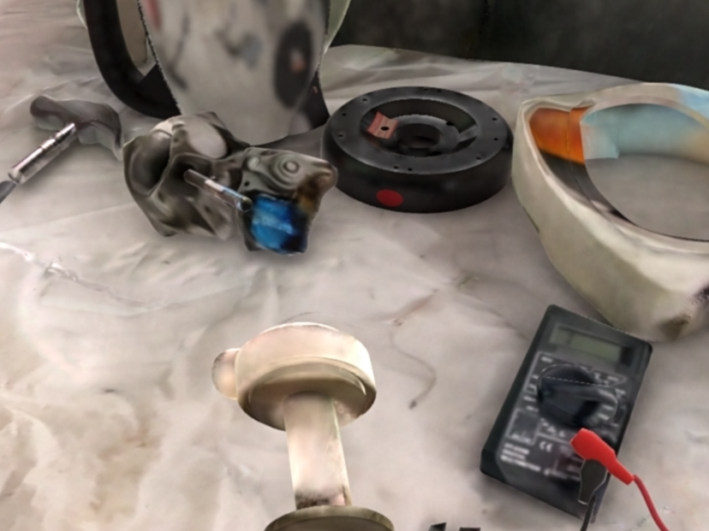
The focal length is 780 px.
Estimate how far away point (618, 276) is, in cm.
50.0
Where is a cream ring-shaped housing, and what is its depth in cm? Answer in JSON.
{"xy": [659, 303], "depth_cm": 49.7}
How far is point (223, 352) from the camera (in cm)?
18.4
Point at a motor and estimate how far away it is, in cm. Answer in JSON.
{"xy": [189, 172], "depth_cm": 54.6}
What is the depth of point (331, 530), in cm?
14.1
